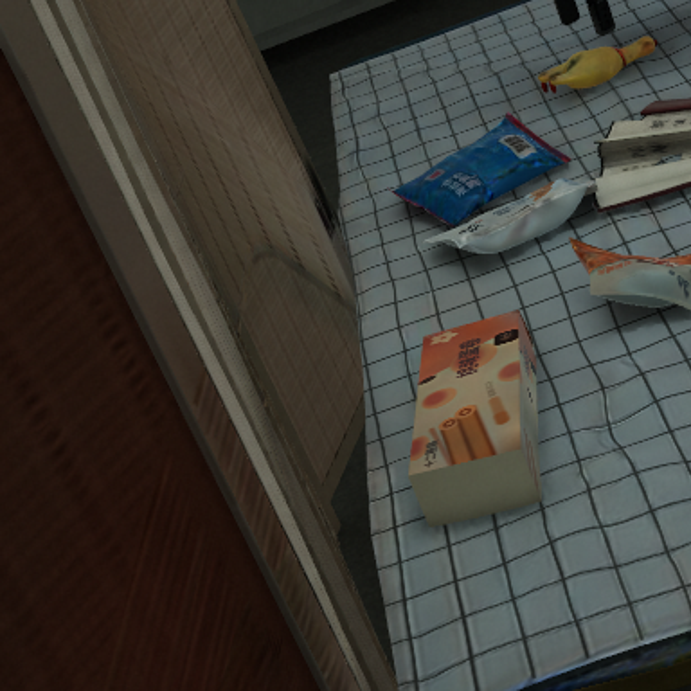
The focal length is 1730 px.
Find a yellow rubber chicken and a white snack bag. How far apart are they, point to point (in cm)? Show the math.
Yellow rubber chicken: pixel (591, 65), depth ≈ 194.0 cm
White snack bag: pixel (537, 211), depth ≈ 164.4 cm
Gap across the image ≈ 20.1 cm
Depth gap = 194.0 − 164.4 = 29.6 cm
Total distance = √(gap across the image² + depth gap²) = √(20.1² + 29.6²) = 35.8 cm
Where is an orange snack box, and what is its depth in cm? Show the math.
Location: (492, 355)
Edge pixels: (414, 421), (537, 415)
Size in pixels = √((537 − 414)² + (421 − 415)²) = 123 px
Real size ≈ 9.9 cm
Distance = focal length × real size / size in pixels = 1730 × 9.9 / 123 = 139.2 cm
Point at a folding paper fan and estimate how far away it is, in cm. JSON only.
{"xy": [690, 125], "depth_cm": 173.2}
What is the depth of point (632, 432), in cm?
132.6
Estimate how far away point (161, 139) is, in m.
2.462
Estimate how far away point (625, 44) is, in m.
2.047
